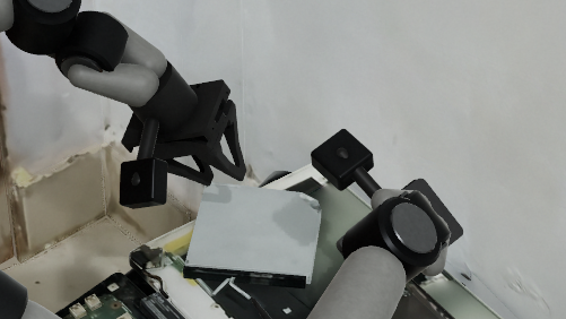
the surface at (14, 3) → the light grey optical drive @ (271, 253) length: 37 cm.
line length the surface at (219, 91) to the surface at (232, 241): 18 cm.
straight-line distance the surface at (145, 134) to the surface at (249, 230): 19 cm.
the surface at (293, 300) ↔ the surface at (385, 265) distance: 39 cm.
